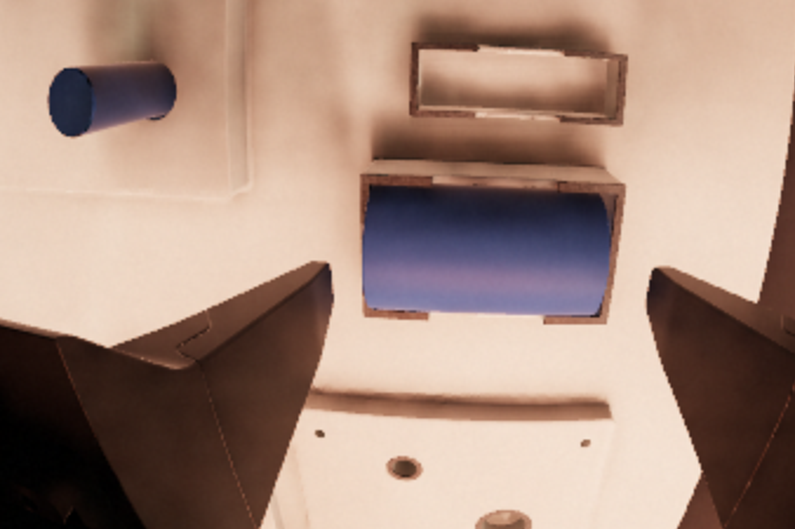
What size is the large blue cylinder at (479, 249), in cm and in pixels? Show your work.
True size: about 5.7 cm
Endpoints: (362, 249), (608, 249)
Size in pixels = 608 - 362 = 246 px
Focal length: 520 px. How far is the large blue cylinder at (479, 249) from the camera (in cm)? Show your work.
Depth = focal length * true size / size in pixels = 520 * 5.7 / 246 = 12.0 cm
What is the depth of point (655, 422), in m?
0.166
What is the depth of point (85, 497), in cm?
3.8
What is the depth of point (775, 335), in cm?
6.6
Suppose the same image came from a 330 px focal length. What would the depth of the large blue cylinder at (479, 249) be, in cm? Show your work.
Depth = focal length * true size / size in pixels = 330 * 5.7 / 246 = 7.6 cm
